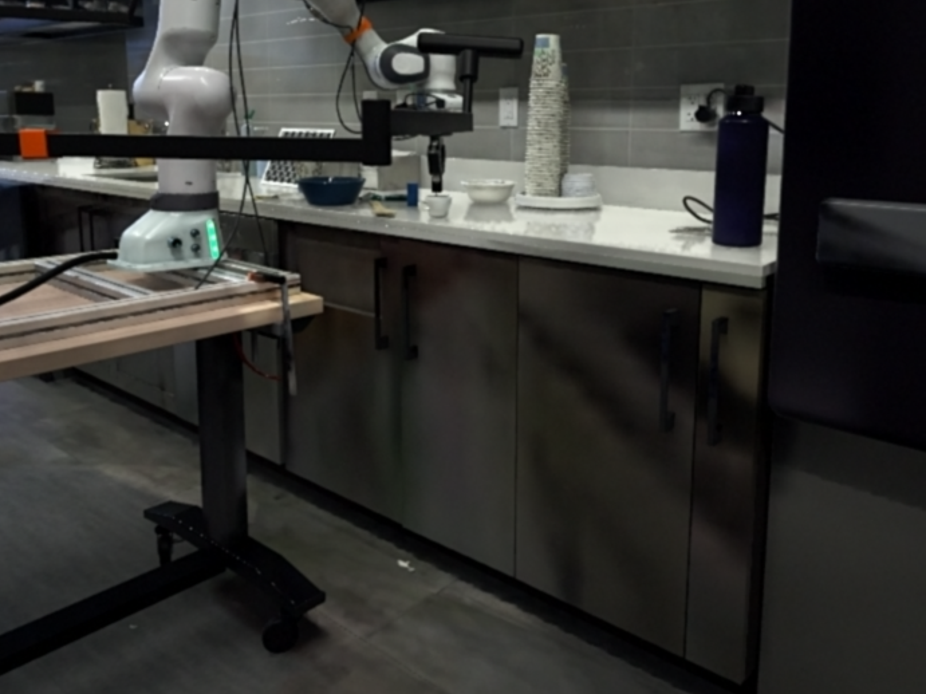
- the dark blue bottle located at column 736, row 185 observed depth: 5 feet
